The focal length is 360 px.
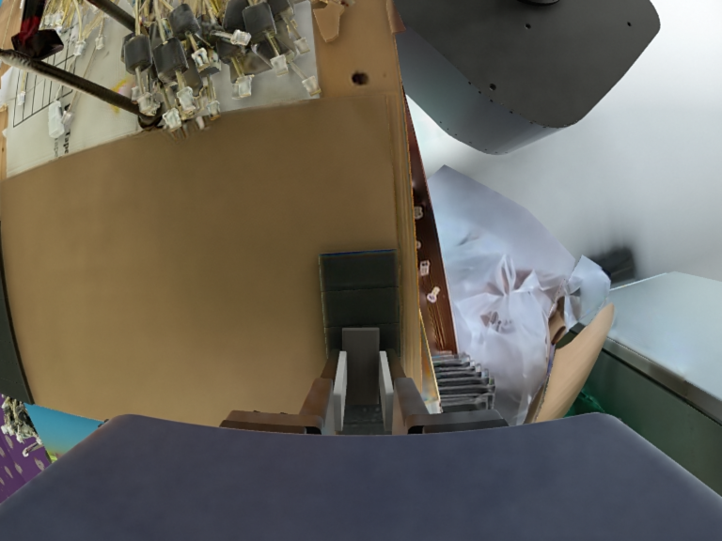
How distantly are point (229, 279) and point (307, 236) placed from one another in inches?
2.02

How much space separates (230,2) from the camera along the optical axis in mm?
154

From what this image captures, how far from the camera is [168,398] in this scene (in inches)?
7.97

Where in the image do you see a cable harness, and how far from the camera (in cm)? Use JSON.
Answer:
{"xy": [164, 56], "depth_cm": 14.1}

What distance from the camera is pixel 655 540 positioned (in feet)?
0.098

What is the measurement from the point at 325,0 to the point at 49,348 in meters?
0.320

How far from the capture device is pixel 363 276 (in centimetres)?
18.4

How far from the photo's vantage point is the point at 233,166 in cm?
18.3

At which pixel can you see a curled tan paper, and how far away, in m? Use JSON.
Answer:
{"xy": [569, 360], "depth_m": 0.493}

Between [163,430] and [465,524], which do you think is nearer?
[465,524]

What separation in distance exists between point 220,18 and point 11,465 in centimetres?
132.7

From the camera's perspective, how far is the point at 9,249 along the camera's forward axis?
19.2 centimetres

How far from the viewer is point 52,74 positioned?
0.094 meters

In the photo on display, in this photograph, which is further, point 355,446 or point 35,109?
point 35,109

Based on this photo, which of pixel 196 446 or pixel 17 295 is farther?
pixel 17 295

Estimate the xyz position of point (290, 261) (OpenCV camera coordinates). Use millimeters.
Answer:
(-38, -5, 189)

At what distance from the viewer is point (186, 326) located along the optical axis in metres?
0.195

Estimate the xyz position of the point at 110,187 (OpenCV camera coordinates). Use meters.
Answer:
(-0.161, -0.054, 0.185)

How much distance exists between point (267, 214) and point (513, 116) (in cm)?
51.3
